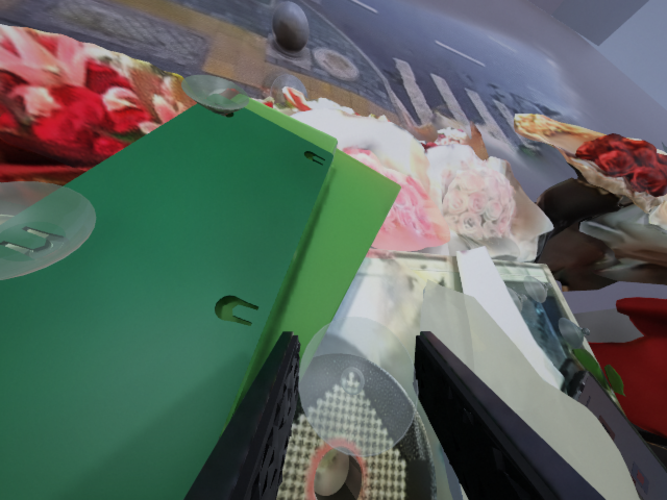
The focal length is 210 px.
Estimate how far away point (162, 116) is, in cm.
34.7
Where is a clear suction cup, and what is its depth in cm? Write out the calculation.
Location: (364, 393)
Edges: (298, 386), (417, 386)
Size in the image = 417 - 298 = 119 px
Real size ≈ 4.2 cm
Distance from the camera = focal length × real size / size in the image = 210 × 4.2 / 119 = 7.4 cm
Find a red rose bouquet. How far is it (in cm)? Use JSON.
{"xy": [600, 178], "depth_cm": 52.2}
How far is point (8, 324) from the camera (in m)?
0.070
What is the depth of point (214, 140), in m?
0.145
